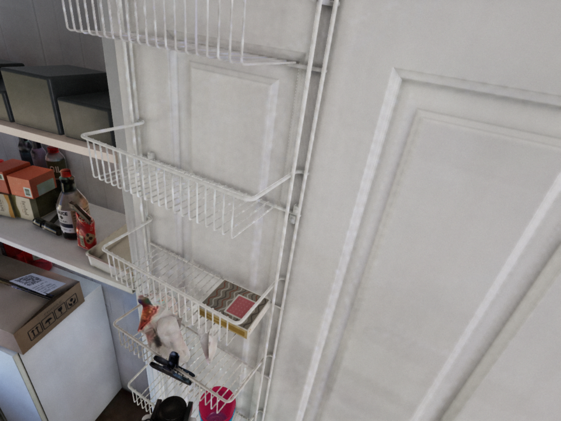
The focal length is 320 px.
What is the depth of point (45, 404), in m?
1.31
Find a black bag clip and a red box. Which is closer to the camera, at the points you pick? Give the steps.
Black bag clip: at (170, 364), depth ≈ 56.0 cm
Red box: at (5, 186), depth ≈ 103.7 cm
Depths: 56.0 < 103.7
Answer: black bag clip
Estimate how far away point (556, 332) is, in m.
0.36
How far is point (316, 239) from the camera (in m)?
0.47
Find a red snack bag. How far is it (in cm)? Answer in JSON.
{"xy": [88, 227], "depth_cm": 92.3}
